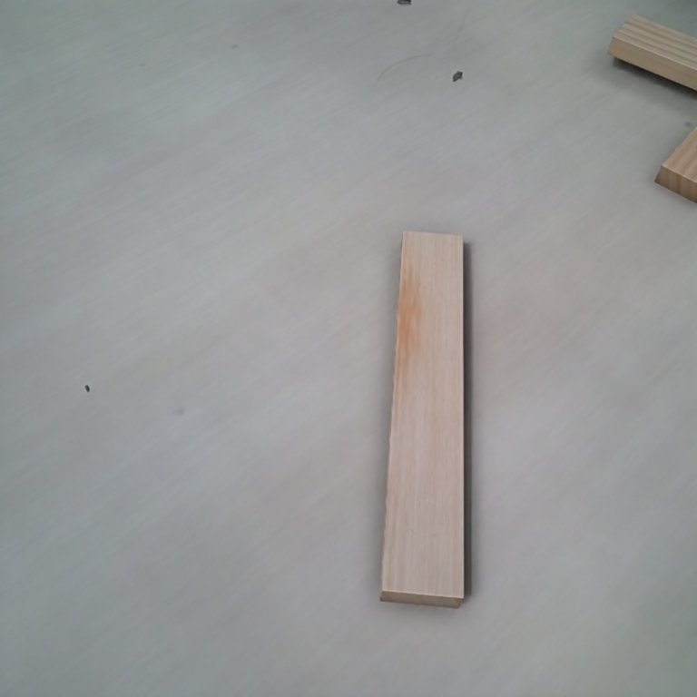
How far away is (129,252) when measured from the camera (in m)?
0.230

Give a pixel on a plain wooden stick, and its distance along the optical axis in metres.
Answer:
(438, 380), 0.200 metres

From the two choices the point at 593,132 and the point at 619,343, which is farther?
the point at 593,132

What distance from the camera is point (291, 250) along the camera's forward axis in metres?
0.233

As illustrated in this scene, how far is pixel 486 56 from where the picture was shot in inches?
11.54

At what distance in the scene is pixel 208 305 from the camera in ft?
0.722

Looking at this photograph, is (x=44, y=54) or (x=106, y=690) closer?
(x=106, y=690)

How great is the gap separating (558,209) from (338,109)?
0.271 feet

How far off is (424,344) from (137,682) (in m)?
0.103

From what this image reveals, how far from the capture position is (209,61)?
0.285 m

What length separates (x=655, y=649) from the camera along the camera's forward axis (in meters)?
0.170

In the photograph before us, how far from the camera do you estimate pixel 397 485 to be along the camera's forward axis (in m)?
0.182

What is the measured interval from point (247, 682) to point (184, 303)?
102 mm

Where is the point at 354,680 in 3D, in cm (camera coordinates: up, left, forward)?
(-6.9, -0.1, 16.4)

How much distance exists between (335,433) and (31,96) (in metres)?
0.166

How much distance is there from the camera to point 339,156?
258mm

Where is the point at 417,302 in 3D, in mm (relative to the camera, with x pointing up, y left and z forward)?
(12, -19, 214)

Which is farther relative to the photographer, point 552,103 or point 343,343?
point 552,103
